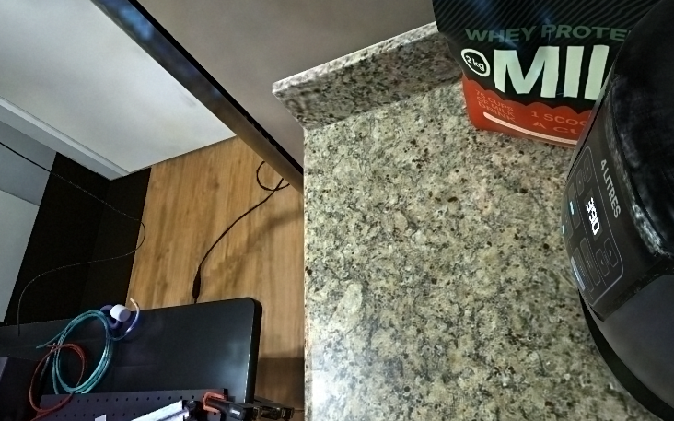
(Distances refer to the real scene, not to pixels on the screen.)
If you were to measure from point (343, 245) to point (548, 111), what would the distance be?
1.011 ft

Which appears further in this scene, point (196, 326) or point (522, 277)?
point (196, 326)

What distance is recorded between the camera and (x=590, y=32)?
1.289 feet

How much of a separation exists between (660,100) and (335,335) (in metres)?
0.45

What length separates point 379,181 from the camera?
0.63m

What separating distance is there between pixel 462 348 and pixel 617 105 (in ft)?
1.15

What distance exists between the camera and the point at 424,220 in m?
0.57

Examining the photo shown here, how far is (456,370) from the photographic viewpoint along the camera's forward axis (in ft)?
1.57

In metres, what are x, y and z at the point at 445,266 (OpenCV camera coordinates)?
(0.136, 0.071, 0.536)

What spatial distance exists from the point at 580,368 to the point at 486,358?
0.09m

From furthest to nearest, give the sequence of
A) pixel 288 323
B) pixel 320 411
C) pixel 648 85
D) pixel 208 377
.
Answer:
1. pixel 288 323
2. pixel 208 377
3. pixel 320 411
4. pixel 648 85

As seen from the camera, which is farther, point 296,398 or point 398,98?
point 296,398

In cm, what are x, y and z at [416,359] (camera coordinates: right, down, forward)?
(9.5, 17.7, 50.3)

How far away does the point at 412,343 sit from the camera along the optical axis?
0.51 meters

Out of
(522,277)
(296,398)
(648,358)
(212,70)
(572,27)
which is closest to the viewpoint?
(648,358)

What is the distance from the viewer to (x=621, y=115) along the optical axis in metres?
0.20

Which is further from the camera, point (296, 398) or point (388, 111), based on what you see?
point (296, 398)

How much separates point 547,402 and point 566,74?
332 mm

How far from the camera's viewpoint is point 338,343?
555 millimetres

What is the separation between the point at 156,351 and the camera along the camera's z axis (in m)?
0.83

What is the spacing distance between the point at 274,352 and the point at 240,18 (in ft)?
4.38

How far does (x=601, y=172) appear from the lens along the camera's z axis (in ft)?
0.74

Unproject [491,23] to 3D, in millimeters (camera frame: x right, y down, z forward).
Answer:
(150, -181, 419)
